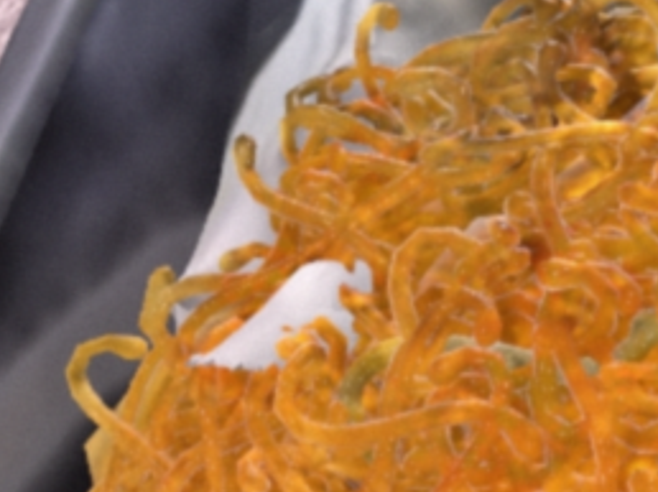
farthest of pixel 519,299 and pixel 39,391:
Pixel 39,391
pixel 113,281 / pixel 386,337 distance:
0.084 metres
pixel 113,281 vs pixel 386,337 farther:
Pixel 113,281
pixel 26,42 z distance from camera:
0.362 metres
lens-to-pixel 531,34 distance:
0.357 metres
